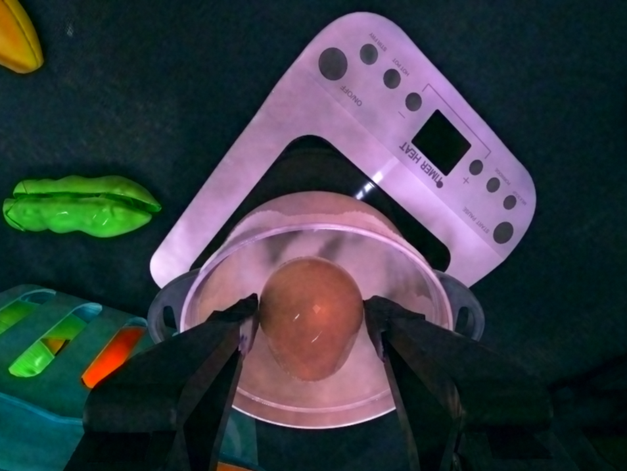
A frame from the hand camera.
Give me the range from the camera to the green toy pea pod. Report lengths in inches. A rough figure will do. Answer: ~7 inches
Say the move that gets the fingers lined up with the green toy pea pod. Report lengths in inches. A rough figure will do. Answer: left: 5 inches and up: 1 inch
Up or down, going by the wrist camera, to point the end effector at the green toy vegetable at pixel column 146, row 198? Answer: up
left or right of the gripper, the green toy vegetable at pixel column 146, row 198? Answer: left
